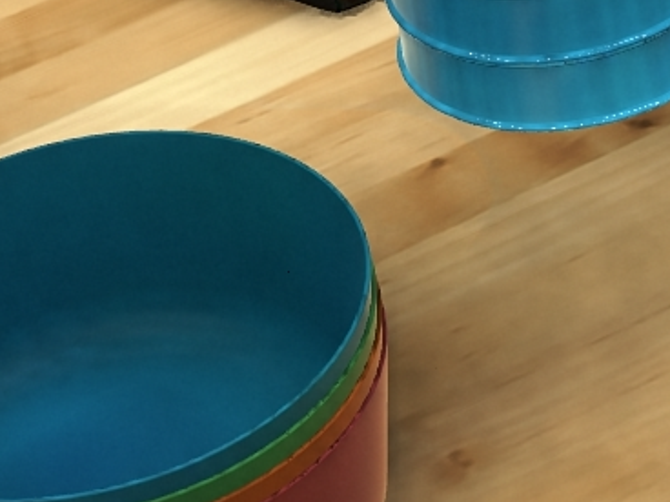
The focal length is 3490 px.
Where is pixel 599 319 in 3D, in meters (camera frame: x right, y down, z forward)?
(0.059, 0.015, 0.774)

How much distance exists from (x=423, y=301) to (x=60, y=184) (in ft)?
0.306

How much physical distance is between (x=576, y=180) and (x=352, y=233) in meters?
0.122

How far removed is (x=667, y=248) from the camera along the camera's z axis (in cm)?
79.0

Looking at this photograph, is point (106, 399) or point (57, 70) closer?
point (106, 399)

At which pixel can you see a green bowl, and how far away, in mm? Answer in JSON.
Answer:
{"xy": [317, 417], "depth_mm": 668}

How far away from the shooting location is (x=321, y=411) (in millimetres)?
669

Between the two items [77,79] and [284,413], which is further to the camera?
[77,79]

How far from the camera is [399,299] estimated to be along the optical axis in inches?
31.17

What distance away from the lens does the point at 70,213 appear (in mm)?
750

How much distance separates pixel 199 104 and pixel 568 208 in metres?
0.109

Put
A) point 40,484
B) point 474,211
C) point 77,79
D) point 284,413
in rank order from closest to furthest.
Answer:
point 284,413 → point 40,484 → point 474,211 → point 77,79

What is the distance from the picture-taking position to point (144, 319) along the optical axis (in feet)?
2.492

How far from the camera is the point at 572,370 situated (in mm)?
761

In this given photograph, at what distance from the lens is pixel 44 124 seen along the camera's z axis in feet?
2.861

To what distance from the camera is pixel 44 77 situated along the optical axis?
2.916 feet

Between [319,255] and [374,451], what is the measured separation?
2.00 inches

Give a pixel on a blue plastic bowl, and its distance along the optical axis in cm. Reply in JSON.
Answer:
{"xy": [79, 262], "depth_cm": 75.5}

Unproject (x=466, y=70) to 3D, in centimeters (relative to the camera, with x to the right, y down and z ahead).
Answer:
(2.7, -3.7, 70.7)
